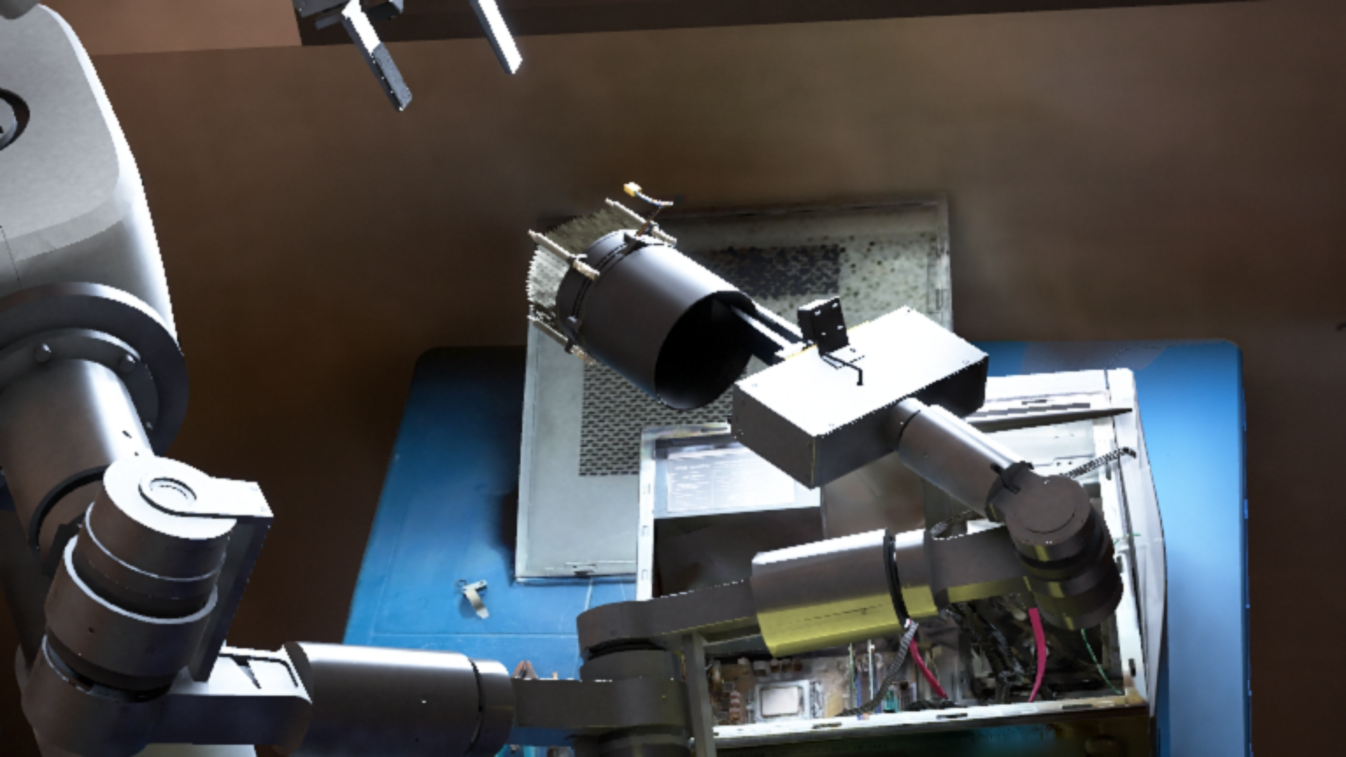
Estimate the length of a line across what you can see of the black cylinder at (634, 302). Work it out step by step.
Real size ≈ 10.4 cm
Edges: (588, 362), (677, 248)
Size in the image = √((677 - 588)² + (362 - 248)²) = 145 px
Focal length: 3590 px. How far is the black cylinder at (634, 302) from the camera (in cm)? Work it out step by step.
Distance = focal length × real size / size in the image = 3590 × 10.4 / 145 = 257.5 cm
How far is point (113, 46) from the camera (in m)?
3.09
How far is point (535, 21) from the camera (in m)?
3.03
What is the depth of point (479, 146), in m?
3.13
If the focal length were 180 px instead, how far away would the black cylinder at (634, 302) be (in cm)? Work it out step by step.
Distance = focal length × real size / size in the image = 180 × 10.4 / 145 = 12.9 cm
